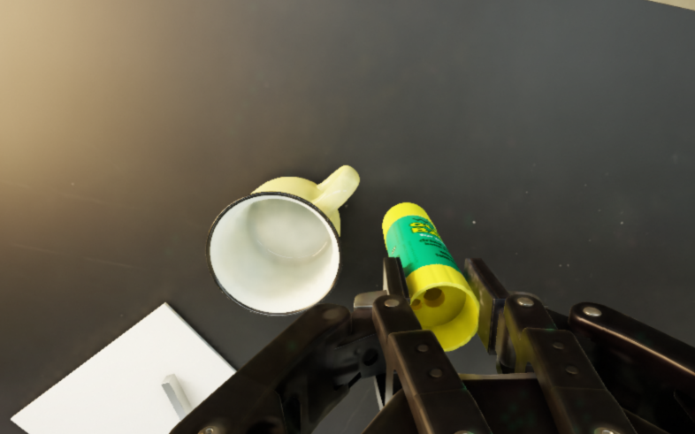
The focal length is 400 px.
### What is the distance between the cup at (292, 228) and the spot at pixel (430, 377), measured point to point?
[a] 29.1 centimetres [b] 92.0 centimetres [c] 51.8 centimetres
[a] 29.1 centimetres

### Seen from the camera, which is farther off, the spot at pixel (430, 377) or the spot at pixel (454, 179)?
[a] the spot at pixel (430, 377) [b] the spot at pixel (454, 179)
[b] the spot at pixel (454, 179)

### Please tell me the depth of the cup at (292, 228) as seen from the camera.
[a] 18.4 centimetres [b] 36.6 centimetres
[b] 36.6 centimetres

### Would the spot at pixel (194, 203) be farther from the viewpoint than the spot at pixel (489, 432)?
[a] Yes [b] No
[a] Yes

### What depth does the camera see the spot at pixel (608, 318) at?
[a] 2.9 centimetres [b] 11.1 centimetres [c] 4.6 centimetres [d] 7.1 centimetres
[b] 11.1 centimetres

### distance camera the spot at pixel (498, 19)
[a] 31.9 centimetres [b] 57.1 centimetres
[a] 31.9 centimetres

